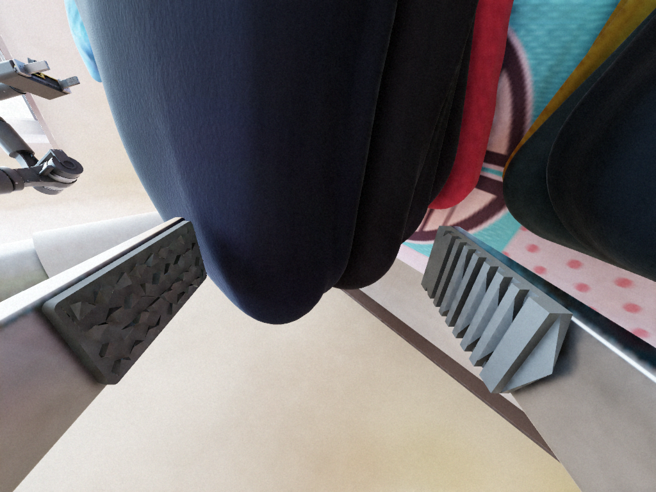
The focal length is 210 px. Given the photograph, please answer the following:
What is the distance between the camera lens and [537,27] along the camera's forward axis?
12.9 cm

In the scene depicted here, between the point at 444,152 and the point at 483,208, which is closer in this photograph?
the point at 444,152

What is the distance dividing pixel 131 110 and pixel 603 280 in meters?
0.29

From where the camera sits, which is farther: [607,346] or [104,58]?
[104,58]

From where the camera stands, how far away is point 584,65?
0.351ft

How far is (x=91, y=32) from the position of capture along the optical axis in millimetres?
95

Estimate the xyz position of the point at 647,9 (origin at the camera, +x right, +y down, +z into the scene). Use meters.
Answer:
(0.139, -0.102, 0.090)

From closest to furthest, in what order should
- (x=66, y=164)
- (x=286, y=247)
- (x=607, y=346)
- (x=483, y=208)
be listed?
(x=607, y=346) → (x=286, y=247) → (x=483, y=208) → (x=66, y=164)

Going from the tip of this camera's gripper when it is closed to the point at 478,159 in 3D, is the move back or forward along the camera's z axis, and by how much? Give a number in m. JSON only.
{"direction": "forward", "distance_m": 0.074}

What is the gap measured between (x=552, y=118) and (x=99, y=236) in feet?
2.12

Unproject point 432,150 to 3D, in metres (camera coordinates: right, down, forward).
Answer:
(0.051, -0.047, 0.102)

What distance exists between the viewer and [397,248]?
0.308 ft

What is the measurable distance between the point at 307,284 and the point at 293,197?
2.8 centimetres

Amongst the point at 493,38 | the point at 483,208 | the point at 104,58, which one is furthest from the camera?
the point at 483,208

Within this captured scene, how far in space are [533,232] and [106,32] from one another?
212 mm

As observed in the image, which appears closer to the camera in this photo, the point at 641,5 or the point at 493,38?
the point at 641,5

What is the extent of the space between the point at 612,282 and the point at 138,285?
10.18 inches

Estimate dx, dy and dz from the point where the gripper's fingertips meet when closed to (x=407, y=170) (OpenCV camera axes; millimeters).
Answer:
(33, -31, 4)

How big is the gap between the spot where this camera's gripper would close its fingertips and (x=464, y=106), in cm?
14.3

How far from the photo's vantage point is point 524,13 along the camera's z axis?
131 mm

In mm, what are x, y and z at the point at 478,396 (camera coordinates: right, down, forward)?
(534, 532, 734)

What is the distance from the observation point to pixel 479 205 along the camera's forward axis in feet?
0.59

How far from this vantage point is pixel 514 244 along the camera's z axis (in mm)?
172

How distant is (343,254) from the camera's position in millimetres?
76

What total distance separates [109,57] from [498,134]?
23.0cm

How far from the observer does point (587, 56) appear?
0.351ft

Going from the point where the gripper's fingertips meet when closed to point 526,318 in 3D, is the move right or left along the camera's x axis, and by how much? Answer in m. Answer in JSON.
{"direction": "right", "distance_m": 0.040}
